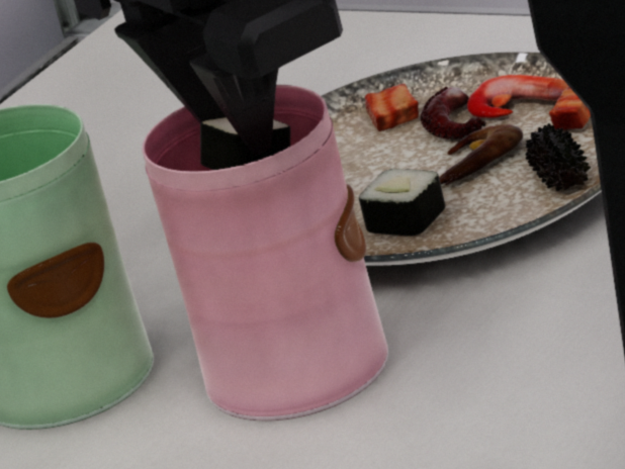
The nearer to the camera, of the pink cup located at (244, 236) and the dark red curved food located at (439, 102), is the pink cup.
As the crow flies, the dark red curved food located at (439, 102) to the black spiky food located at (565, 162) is 0.15 m.
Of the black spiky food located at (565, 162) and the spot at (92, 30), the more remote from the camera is the spot at (92, 30).
